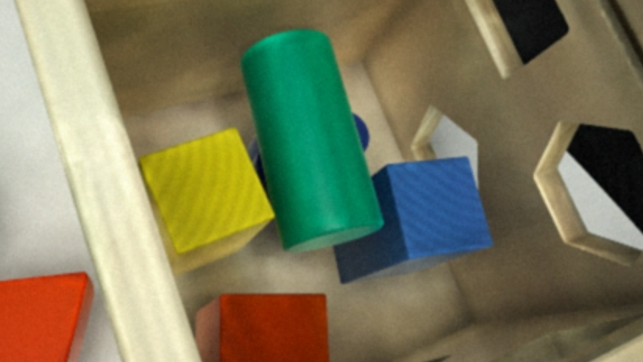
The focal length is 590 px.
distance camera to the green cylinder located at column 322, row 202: 16.0 centimetres
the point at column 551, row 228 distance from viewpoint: 18.4 centimetres
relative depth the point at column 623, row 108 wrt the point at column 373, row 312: -7.7 centimetres
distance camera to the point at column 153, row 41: 17.2 centimetres
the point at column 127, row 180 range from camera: 8.5 centimetres
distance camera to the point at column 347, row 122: 17.1 centimetres
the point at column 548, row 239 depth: 18.7 centimetres
